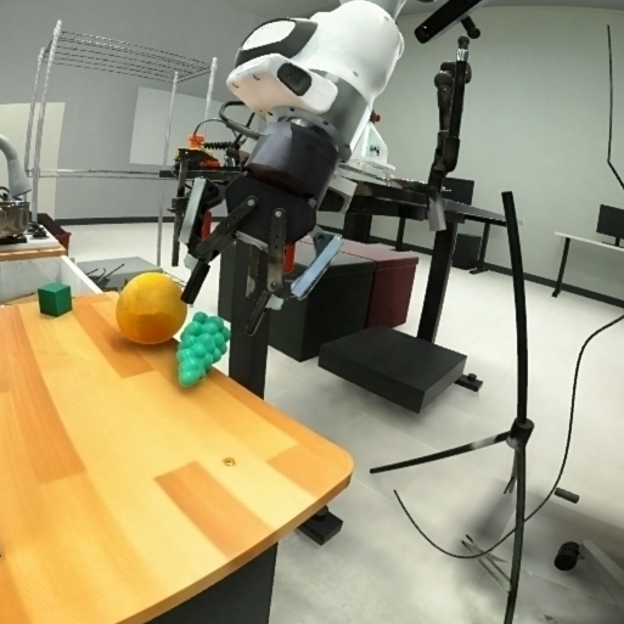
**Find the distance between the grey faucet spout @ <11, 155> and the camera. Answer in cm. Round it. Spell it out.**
Thirty-nine centimetres.

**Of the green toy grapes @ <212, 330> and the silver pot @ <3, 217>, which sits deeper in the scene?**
The silver pot.

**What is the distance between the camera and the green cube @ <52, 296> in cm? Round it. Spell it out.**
Thirty-three centimetres.

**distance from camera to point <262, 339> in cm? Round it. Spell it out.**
Seventy-eight centimetres.

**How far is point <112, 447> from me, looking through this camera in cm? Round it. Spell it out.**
Nineteen centimetres.

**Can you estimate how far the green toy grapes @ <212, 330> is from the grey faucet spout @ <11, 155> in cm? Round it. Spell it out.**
Forty-five centimetres.

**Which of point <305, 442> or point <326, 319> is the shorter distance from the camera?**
Point <305, 442>.

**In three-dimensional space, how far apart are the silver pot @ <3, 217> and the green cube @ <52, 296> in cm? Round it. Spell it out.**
Forty centimetres.

